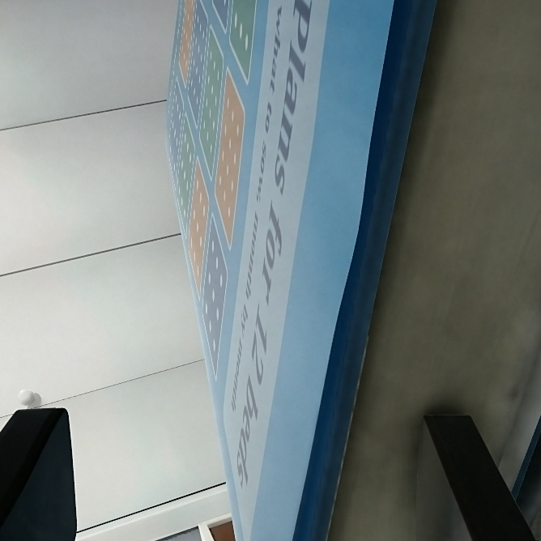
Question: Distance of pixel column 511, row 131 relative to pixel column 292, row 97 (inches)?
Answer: The segment joining pixel column 292, row 97 and pixel column 511, row 131 has a length of 1.6 in.

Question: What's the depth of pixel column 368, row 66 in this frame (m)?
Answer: Looking through the camera, pixel column 368, row 66 is about 0.078 m away.

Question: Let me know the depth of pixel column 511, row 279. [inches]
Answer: The range from the camera to pixel column 511, row 279 is 3.7 in.

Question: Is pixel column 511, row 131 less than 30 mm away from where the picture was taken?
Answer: nope

